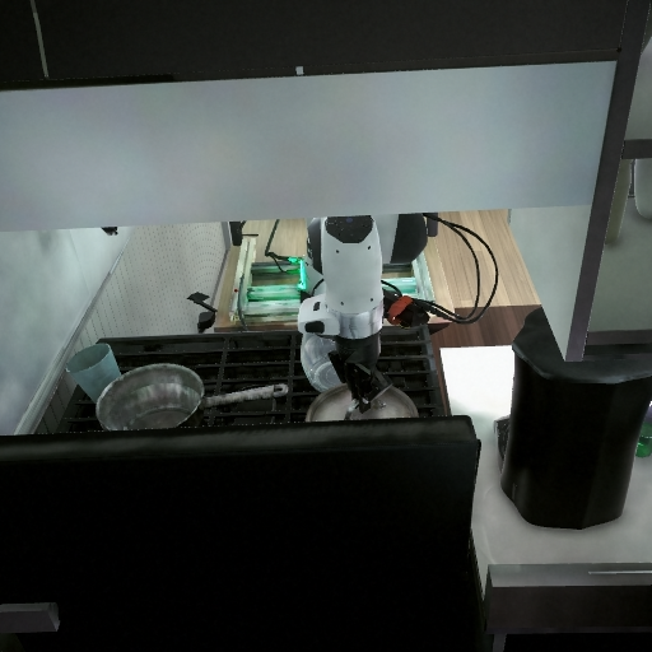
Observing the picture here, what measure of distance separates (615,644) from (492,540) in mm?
242

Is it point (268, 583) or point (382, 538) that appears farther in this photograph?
point (268, 583)

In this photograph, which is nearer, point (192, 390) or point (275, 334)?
point (192, 390)

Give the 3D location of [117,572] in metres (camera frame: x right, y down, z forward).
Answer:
(-0.323, 0.382, 1.078)

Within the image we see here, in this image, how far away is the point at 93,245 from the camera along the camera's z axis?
1.785 meters

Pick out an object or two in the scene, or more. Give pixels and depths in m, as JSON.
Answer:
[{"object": "stove grate", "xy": [134, 339], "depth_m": 1.563}, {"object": "metal cooking pan", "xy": [152, 405], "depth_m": 1.358}]

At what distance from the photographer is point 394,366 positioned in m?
1.500

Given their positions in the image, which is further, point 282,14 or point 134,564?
point 134,564

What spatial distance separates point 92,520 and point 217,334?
0.622m

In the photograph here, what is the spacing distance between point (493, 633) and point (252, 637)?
40.9 centimetres

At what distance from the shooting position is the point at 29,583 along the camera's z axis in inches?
43.18

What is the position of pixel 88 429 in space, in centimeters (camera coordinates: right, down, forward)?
(-47.2, 20.6, 138.1)

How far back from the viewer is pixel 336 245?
3.136ft

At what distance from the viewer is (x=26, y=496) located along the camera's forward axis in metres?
0.978

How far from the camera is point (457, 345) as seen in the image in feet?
9.865

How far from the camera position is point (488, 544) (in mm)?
1106

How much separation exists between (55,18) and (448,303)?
1.339 metres

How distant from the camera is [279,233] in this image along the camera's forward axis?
212.9 centimetres
